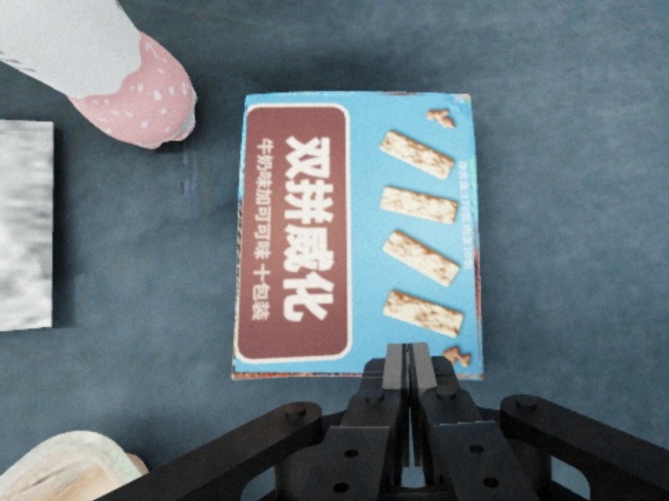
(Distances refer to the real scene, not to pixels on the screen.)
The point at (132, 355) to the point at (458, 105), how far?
25.7cm
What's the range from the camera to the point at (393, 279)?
24.6cm
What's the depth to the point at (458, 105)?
25.3cm
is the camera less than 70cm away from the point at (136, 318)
yep
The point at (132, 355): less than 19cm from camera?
nope
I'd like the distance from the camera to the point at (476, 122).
30.5cm
